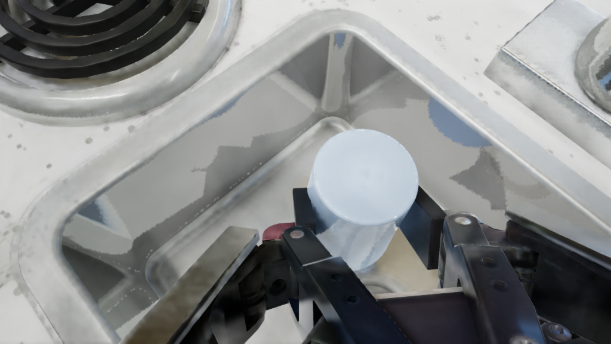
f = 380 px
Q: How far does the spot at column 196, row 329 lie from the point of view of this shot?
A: Approximately 88 millimeters.
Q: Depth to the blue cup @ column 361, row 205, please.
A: Approximately 133 millimeters.
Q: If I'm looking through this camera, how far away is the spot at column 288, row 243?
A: Approximately 116 millimeters.
